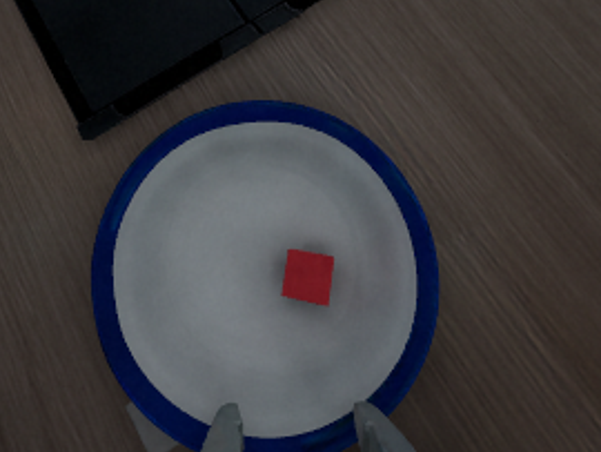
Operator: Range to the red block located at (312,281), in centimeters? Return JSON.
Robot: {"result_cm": 15.6}
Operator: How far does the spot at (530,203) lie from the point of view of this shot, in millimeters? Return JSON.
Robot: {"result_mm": 195}
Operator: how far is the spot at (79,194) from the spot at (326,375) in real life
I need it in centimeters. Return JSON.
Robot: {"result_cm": 15.2}
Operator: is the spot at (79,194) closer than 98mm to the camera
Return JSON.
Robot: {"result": false}
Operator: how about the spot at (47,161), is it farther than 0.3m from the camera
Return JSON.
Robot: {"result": false}
